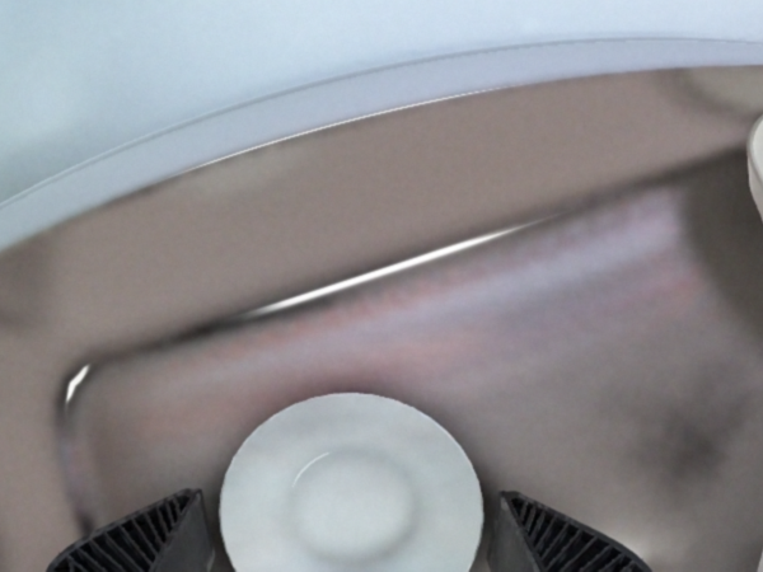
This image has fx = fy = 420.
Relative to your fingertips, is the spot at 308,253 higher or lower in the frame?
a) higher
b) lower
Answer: a)
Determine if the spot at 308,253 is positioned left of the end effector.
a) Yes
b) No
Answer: a)
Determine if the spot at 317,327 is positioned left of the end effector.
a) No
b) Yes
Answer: b)
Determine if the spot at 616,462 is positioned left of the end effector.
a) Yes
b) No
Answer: b)
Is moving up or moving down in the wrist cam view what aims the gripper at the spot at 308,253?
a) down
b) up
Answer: b)
